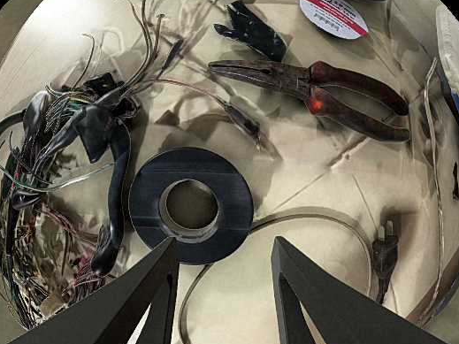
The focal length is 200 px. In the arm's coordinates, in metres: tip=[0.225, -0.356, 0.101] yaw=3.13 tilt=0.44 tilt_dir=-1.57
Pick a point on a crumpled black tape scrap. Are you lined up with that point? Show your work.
Crumpled black tape scrap: at (239, 19)
Where the gripper would land: (225, 230)
Error right in the picture ≈ 0.010 m
Error up in the picture ≈ 0.149 m
Picture right, in the arm's axes = (cos(yaw), sin(yaw)) = (cos(3.13), sin(3.13)) = (-1.000, 0.012)
Picture up, in the arm's axes = (-sin(yaw), cos(yaw)) = (-0.012, -1.000)
Move = error right × picture right + error up × picture up = 0.010 × (-1.000, 0.012) + 0.149 × (-0.012, -1.000) = (-0.012, -0.149) m
Target = tip + move = (0.225, -0.356) + (-0.012, -0.149) = (0.213, -0.505) m
Length of the move = √((-0.012)² + (-0.149)²) = 0.149 m
Lined up (within 0.02 m)? 0.149 ≥ 0.02, so no
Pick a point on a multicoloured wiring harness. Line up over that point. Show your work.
Multicoloured wiring harness: at (45, 109)
Where the gripper would land: (225, 230)
Error right in the picture ≈ -0.143 m
Error up in the picture ≈ 0.090 m
Picture right, in the arm's axes = (cos(yaw), sin(yaw)) = (cos(3.13), sin(3.13)) = (-1.000, 0.012)
Picture up, in the arm's axes = (-sin(yaw), cos(yaw)) = (-0.012, -1.000)
Move = error right × picture right + error up × picture up = -0.143 × (-1.000, 0.012) + 0.090 × (-0.012, -1.000) = (0.142, -0.092) m
Target = tip + move = (0.225, -0.356) + (0.142, -0.092) = (0.367, -0.448) m
Length of the move = √(0.142² + (-0.092)²) = 0.169 m
Already lined up (within 0.02 m)? 0.169 ≥ 0.02, so no
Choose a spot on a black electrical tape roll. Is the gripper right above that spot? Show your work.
Black electrical tape roll: at (142, 208)
Where the gripper would land: (225, 230)
Error right in the picture ≈ -0.049 m
Error up in the picture ≈ 0.012 m
Picture right, in the arm's axes = (cos(yaw), sin(yaw)) = (cos(3.13), sin(3.13)) = (-1.000, 0.012)
Picture up, in the arm's axes = (-sin(yaw), cos(yaw)) = (-0.012, -1.000)
Move = error right × picture right + error up × picture up = -0.049 × (-1.000, 0.012) + 0.012 × (-0.012, -1.000) = (0.049, -0.013) m
Target = tip + move = (0.225, -0.356) + (0.049, -0.013) = (0.274, -0.369) m
Length of the move = √(0.049² + (-0.013)²) = 0.051 m
Lined up (within 0.02 m)? 0.051 ≥ 0.02, so no
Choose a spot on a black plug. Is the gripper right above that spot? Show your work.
Black plug: at (382, 252)
Where the gripper would land: (225, 230)
Error right in the picture ≈ 0.118 m
Error up in the picture ≈ -0.024 m
Picture right, in the arm's axes = (cos(yaw), sin(yaw)) = (cos(3.13), sin(3.13)) = (-1.000, 0.012)
Picture up, in the arm's axes = (-sin(yaw), cos(yaw)) = (-0.012, -1.000)
Move = error right × picture right + error up × picture up = 0.118 × (-1.000, 0.012) + (-0.024) × (-0.012, -1.000) = (-0.118, 0.025) m
Target = tip + move = (0.225, -0.356) + (-0.118, 0.025) = (0.107, -0.331) m
Length of the move = √((-0.118)² + 0.025²) = 0.121 m
Lined up (within 0.02 m)? 0.121 ≥ 0.02, so no
